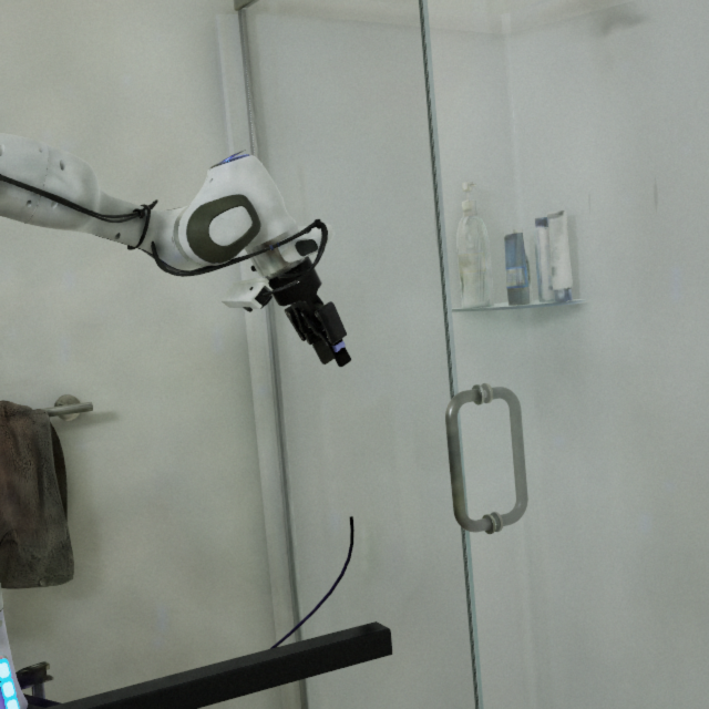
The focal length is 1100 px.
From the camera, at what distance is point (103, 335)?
7.452 ft

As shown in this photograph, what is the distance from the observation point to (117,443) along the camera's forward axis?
2.294m

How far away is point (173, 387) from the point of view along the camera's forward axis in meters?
2.343

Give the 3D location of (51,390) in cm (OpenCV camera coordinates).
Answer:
(-61.5, 7.3, 222.8)

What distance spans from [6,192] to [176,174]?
3.061 ft

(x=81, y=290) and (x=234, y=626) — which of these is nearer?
(x=81, y=290)

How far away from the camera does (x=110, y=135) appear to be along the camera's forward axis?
7.421 ft

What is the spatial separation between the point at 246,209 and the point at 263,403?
0.911m

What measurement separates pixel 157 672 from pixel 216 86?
49.77 inches

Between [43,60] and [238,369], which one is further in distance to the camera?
[238,369]

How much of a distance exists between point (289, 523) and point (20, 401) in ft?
2.120

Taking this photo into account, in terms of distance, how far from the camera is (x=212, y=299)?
2375mm

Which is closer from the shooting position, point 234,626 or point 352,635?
point 352,635

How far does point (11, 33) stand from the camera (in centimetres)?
216.6

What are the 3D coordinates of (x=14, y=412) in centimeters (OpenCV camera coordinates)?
(-65.4, 11.2, 211.5)

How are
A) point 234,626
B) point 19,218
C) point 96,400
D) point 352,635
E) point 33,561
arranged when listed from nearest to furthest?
point 352,635 → point 19,218 → point 33,561 → point 96,400 → point 234,626

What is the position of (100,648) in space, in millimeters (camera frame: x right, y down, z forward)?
(-531, 614, 2293)

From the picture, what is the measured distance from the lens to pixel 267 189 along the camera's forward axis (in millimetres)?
1614

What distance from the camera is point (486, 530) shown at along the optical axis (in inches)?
67.11

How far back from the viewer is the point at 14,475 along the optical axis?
2.079m

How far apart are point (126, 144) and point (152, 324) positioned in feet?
1.234

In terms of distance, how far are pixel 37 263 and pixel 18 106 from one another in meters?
0.310

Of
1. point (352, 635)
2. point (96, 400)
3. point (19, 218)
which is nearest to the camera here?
point (352, 635)
